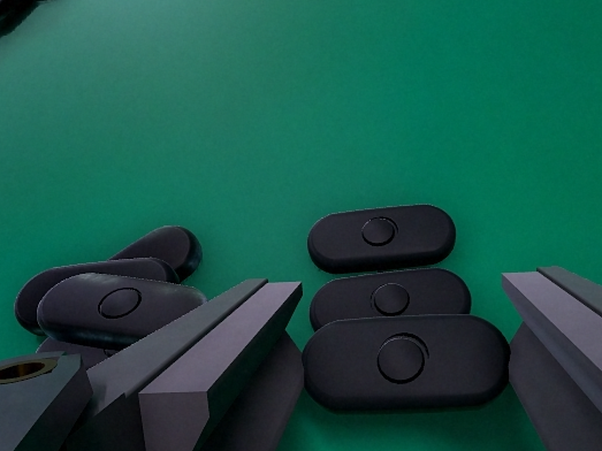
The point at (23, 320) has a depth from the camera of fifteen centimetres.
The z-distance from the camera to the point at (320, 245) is fifteen centimetres.
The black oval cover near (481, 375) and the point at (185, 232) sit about ten centimetres from each other.
